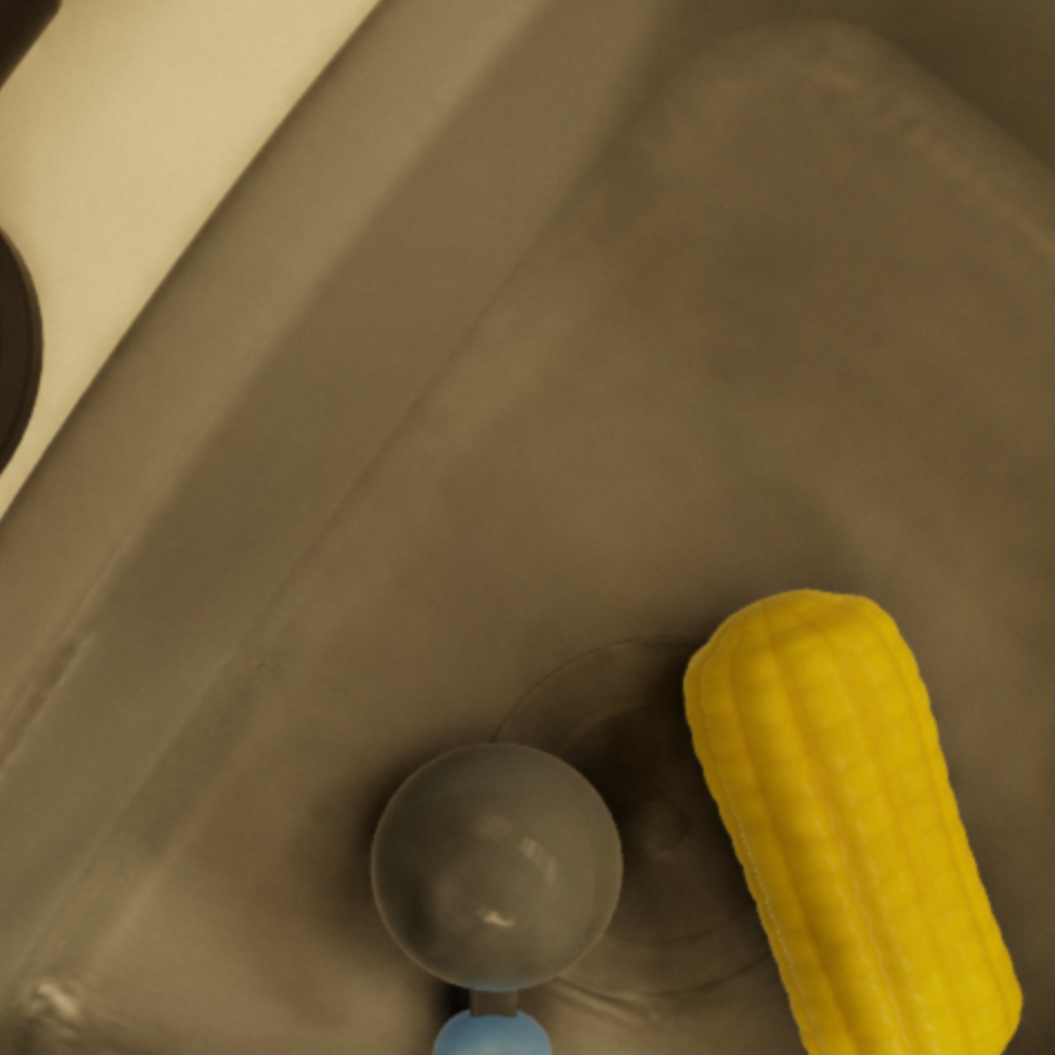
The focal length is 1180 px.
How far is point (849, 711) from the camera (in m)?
0.138
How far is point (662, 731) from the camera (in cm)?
17.2
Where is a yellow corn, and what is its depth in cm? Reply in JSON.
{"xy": [780, 726], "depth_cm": 14.0}
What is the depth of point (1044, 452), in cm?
16.5
